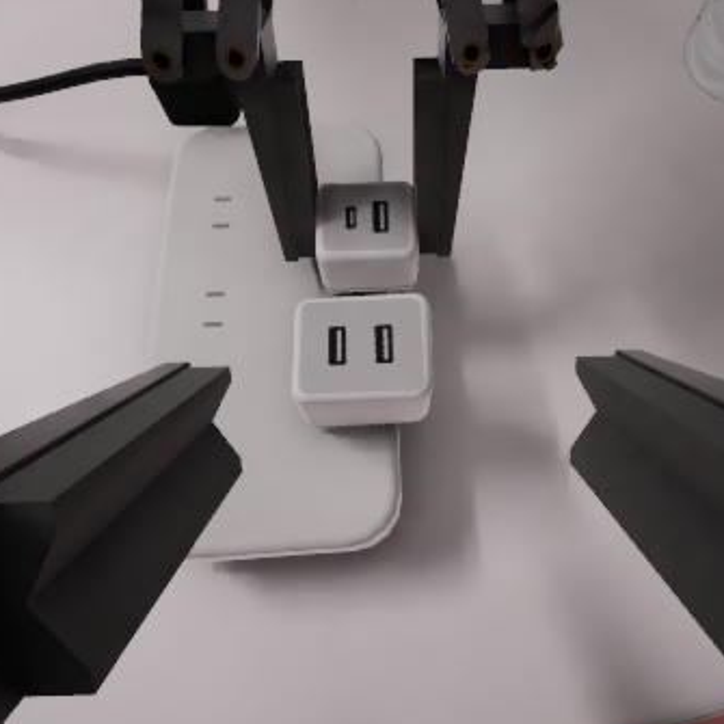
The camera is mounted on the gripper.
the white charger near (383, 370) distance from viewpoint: 16.3 centimetres.
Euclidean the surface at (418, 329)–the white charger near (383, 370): 1.7 centimetres.
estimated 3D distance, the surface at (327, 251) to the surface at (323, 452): 6.7 centimetres.
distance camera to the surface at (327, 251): 18.7 centimetres.
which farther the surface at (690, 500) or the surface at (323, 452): The surface at (323, 452).
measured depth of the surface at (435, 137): 17.2 centimetres.
